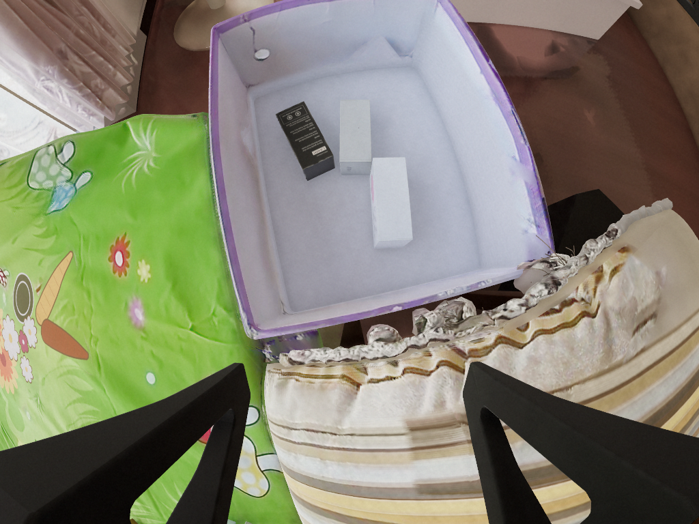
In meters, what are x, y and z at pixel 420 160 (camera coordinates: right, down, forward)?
(0.087, -0.124, 0.361)

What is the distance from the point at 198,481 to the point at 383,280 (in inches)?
11.93

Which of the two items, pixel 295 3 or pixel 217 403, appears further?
pixel 295 3

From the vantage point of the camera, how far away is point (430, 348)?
174 mm

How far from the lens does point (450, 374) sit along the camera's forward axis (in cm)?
15.2

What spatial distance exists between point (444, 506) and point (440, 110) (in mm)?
409

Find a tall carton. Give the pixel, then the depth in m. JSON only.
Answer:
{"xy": [358, 140], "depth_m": 0.320}

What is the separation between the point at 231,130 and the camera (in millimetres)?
261

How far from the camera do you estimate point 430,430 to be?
0.139 m

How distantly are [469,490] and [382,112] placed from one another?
1.296 ft

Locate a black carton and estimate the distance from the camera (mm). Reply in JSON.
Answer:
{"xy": [301, 143], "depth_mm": 326}

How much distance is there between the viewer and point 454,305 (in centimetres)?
19.1

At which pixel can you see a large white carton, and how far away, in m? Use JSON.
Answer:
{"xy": [394, 185], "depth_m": 0.295}

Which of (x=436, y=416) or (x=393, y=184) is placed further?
(x=393, y=184)

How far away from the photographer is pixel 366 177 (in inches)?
14.18

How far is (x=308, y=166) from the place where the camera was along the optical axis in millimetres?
323

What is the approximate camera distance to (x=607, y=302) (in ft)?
0.441

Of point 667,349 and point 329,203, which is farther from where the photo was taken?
point 329,203

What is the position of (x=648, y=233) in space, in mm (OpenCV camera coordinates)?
(224, -22, 155)

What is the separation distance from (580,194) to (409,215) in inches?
22.59
